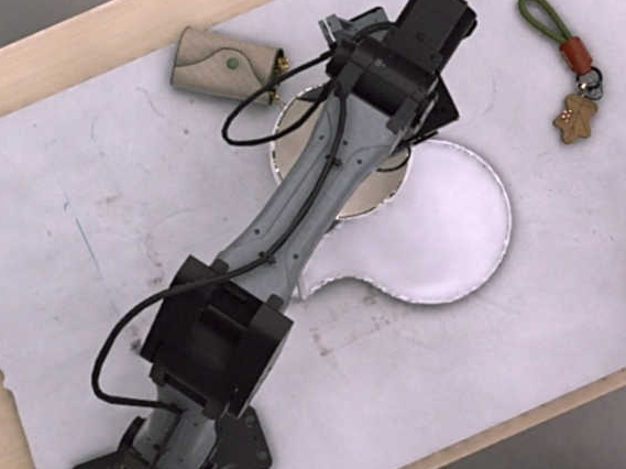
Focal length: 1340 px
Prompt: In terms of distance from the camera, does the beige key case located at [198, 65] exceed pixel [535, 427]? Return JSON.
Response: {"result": false}

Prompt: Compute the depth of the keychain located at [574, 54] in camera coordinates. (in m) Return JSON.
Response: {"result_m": 1.41}

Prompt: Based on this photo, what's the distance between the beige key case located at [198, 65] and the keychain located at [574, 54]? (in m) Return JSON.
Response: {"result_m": 0.40}

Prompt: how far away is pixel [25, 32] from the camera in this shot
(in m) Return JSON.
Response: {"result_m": 2.08}

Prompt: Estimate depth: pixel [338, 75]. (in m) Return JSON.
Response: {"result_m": 1.06}

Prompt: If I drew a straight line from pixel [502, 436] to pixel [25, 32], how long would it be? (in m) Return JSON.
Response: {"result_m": 1.08}

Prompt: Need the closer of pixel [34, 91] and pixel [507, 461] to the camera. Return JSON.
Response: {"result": "pixel [34, 91]"}

